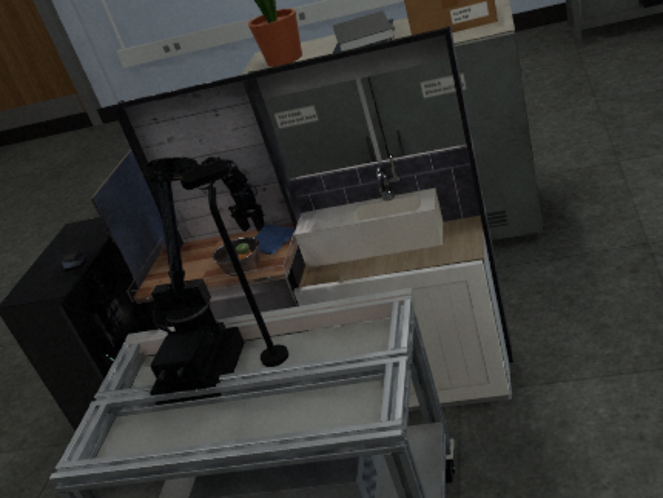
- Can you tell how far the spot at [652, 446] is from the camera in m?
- 1.73 m
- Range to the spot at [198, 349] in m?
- 1.54 m
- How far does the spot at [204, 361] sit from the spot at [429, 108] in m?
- 1.21 m
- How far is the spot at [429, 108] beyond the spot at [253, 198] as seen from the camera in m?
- 0.44 m
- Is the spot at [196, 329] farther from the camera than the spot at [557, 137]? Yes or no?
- no
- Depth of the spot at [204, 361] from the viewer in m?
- 1.55 m
